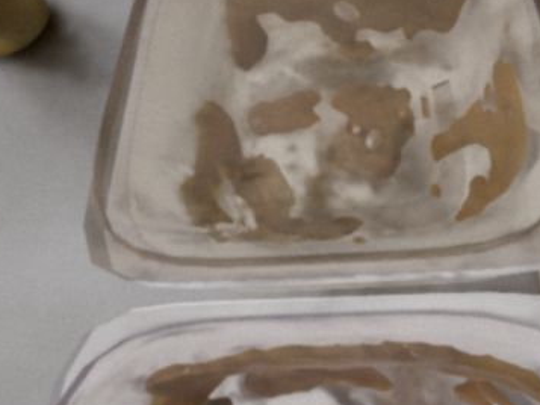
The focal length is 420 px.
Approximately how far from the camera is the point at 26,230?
269 millimetres

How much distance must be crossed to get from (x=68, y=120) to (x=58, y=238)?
0.073 meters

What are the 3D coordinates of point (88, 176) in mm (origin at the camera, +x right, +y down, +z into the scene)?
(-103, -23, 266)

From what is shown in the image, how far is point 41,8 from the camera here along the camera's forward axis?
0.300 metres

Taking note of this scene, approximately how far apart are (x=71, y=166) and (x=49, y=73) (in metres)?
0.076

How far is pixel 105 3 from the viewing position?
0.299 m

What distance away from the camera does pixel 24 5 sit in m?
0.288

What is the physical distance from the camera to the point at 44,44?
0.995 feet

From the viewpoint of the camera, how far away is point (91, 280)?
250 millimetres

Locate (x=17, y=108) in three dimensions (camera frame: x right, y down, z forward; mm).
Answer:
(-162, -70, 294)

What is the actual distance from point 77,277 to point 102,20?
0.171m

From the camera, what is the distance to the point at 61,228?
26.3cm

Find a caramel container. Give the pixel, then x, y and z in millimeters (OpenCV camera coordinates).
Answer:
(248,88), at (-6, -33, 111)

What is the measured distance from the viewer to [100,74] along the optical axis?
0.929 feet
